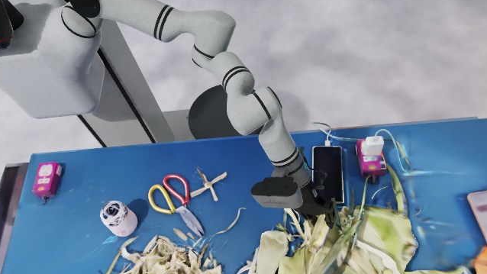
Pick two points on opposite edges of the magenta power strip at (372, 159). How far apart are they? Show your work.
Real size: about 6.6 cm
Edge pixels: (358, 163), (384, 157)
Apparent size = sqrt((384 - 358)^2 + (163 - 157)^2) = 27 px
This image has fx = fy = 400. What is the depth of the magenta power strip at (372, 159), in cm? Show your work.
Depth = focal length * real size / apparent size = 400 * 6.6 / 27 = 97.8 cm
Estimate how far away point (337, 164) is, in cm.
107.3
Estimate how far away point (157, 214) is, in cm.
109.8
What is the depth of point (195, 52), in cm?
81.8
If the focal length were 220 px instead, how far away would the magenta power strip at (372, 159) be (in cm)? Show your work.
Depth = focal length * real size / apparent size = 220 * 6.6 / 27 = 53.8 cm
